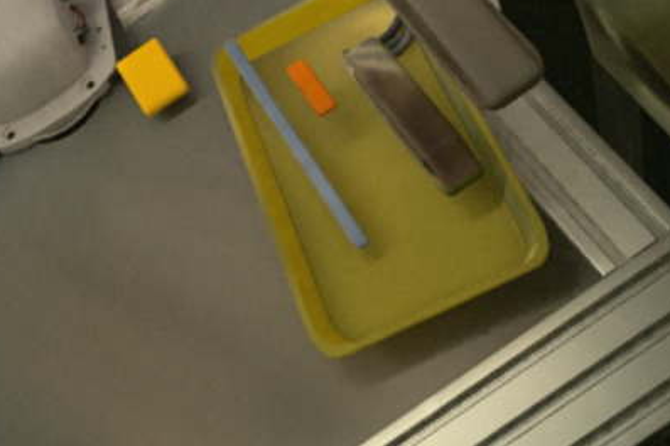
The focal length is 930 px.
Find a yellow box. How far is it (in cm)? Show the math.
Position in the image: (161, 87)
Edges: (131, 91), (173, 63)
Size in pixels = √((173 - 131)² + (91 - 63)²) = 50 px
Actual size ≈ 4.0 cm
Distance from the camera = focal length · actual size / size in pixels = 930 · 4.0 / 50 = 74.4 cm
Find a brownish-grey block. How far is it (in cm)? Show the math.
Position in the image: (385, 97)
Edges: (393, 132), (431, 100)
Size in pixels = √((431 - 393)² + (132 - 100)²) = 50 px
Actual size ≈ 3.3 cm
Distance from the camera = focal length · actual size / size in pixels = 930 · 3.3 / 50 = 61.4 cm
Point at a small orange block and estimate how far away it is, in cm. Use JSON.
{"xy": [323, 105], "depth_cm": 62.9}
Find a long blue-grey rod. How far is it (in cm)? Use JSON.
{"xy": [329, 195], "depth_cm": 61.9}
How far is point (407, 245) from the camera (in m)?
0.610
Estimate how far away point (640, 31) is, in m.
0.541
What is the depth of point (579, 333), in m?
0.558
